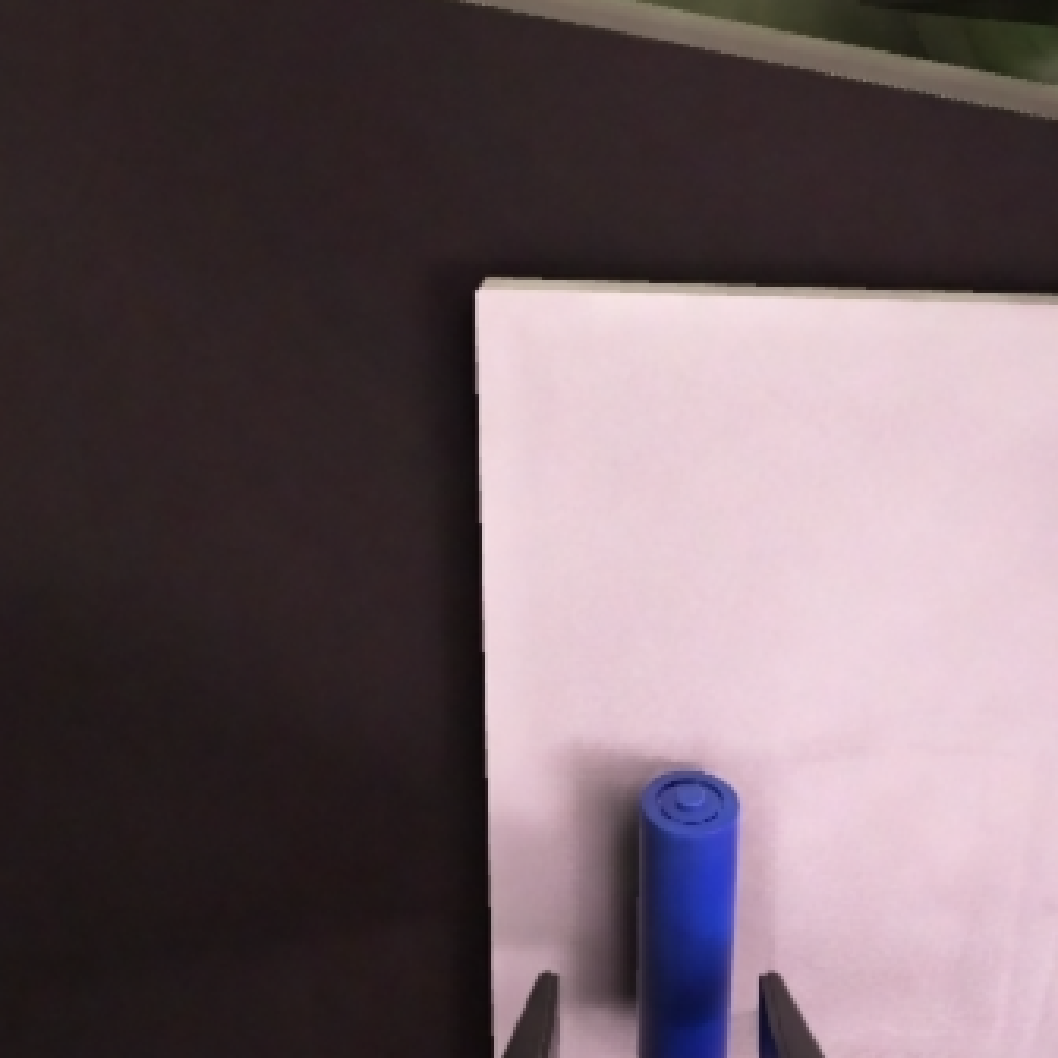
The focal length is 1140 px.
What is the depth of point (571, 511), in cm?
15.6
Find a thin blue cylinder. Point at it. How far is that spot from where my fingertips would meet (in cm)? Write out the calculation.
Where the fingertips would meet: at (659, 1009), depth ≈ 16.6 cm
Thin blue cylinder: at (681, 1053), depth ≈ 17.2 cm
Forward = object depth - fingertip depth = 17.2 - 16.6 = 0.6 cm
Right of the fingertips ≈ 0.4 cm
Down from the fingertips ≈ 1.0 cm
Distance = √(forward² + right² + down²) = √(0.6² + 0.4² + 1.0²) = 1.2 cm
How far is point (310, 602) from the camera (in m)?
0.170
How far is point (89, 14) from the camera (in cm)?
14.1
